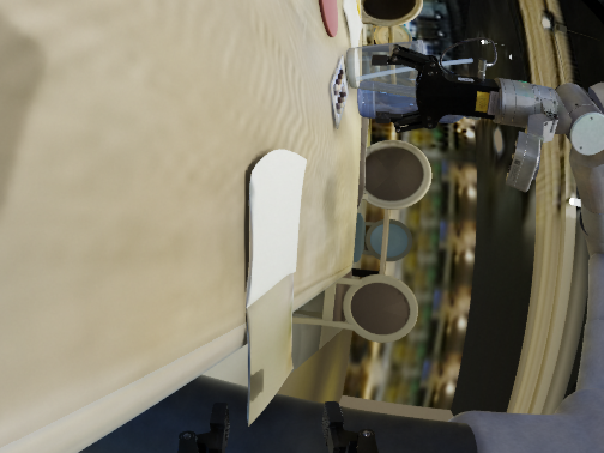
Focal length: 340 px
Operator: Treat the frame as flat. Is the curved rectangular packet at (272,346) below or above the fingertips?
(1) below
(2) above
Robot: 2
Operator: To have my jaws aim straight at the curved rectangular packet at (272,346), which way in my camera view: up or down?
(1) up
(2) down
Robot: 1
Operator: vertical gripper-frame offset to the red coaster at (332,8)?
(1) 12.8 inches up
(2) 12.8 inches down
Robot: 1
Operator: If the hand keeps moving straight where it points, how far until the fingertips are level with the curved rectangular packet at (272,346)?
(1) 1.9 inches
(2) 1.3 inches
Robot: 1
